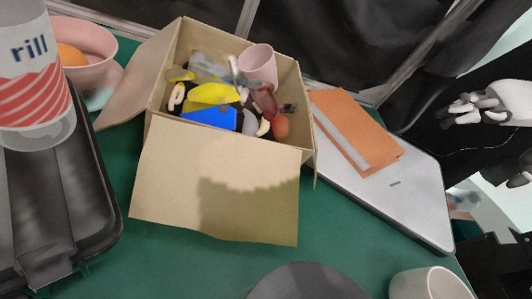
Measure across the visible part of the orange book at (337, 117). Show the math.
Real span ≈ 25.2 cm
Endpoints: (311, 91), (386, 166)
Span in pixels = √((386 − 311)² + (166 − 91)²) = 106 px
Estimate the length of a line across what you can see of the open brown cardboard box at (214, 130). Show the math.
Real span ≈ 33.6 cm
Endpoints: (105, 104), (316, 155)
Span in pixels = √((316 − 105)² + (155 − 104)²) = 217 px
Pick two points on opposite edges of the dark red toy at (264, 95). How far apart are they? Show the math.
Real span ≈ 7.8 cm
Endpoints: (256, 79), (276, 115)
Span in pixels = √((276 − 256)² + (115 − 79)²) = 41 px
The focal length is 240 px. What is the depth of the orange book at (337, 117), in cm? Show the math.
Depth = focal length × real span / span in pixels = 240 × 25.2 / 106 = 57.1 cm
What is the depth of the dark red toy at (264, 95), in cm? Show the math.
Depth = focal length × real span / span in pixels = 240 × 7.8 / 41 = 45.7 cm
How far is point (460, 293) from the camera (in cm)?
34.9
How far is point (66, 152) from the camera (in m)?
0.229
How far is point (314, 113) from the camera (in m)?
0.600
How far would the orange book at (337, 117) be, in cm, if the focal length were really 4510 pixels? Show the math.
Depth = focal length × real span / span in pixels = 4510 × 25.2 / 106 = 1072.2 cm
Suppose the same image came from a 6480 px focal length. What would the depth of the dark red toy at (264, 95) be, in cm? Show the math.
Depth = focal length × real span / span in pixels = 6480 × 7.8 / 41 = 1232.8 cm
